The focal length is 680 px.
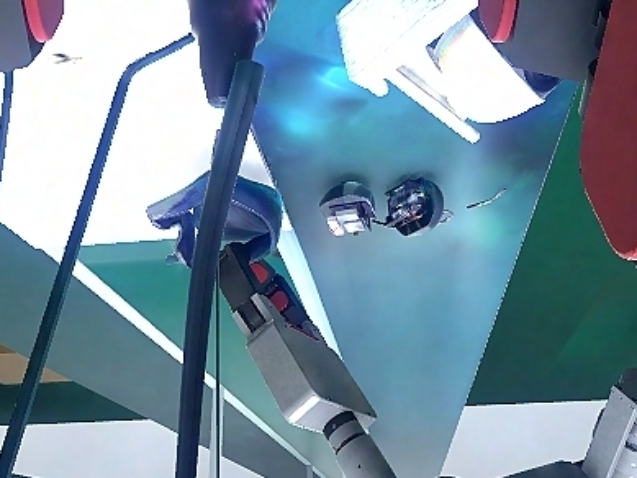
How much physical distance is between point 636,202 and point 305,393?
2.336 feet

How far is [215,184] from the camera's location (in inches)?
8.99

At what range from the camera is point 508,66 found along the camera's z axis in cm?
59.6

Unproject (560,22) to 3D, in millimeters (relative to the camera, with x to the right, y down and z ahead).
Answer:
(47, -42, 127)

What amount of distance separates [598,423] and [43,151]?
77.1cm

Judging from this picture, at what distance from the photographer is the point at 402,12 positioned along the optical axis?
0.57 meters

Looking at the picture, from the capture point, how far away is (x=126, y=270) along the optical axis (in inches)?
53.97

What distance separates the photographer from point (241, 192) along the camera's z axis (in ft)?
2.86

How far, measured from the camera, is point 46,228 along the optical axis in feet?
3.74

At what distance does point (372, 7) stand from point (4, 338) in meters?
1.53

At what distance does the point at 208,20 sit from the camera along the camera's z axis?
243mm

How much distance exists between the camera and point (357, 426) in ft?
2.68

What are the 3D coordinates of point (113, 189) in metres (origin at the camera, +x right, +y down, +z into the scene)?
(-0.309, -0.081, 1.015)
